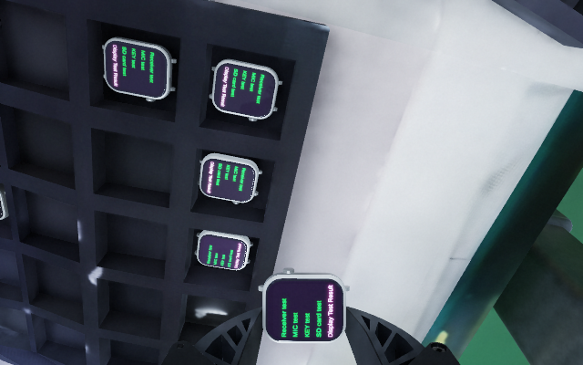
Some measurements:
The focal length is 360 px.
Where along the depth axis is the watch @ (301, 306), counting from the camera (cm)? A rough figure will do.
The depth is 19 cm.
Camera-to-surface at (552, 315) range (cm)? A rough figure will do.
That's 36 cm.
Which is nearer in depth, the surface at (86, 215) or the surface at (268, 29)?
the surface at (268, 29)
